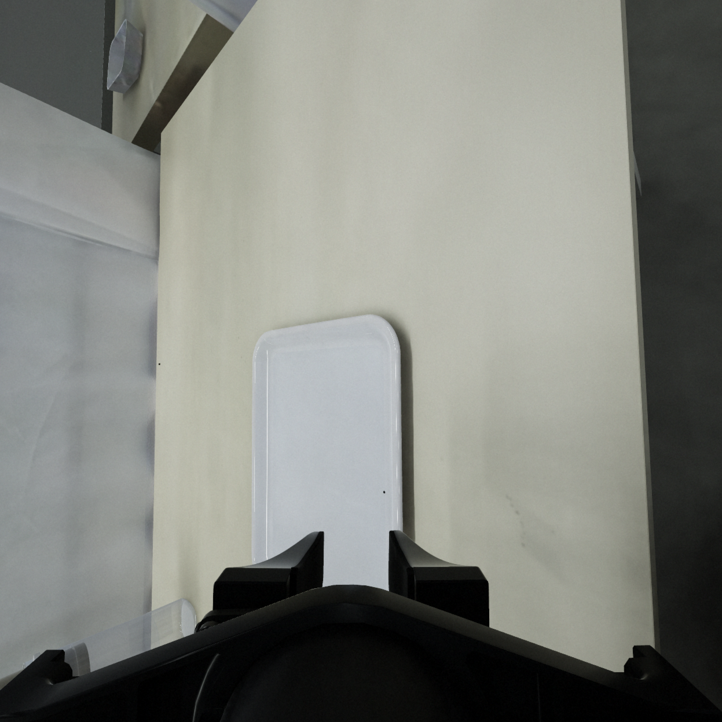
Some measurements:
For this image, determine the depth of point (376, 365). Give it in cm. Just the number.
26.7

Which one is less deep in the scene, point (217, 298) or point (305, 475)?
point (305, 475)

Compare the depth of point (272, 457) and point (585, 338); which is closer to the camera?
point (585, 338)

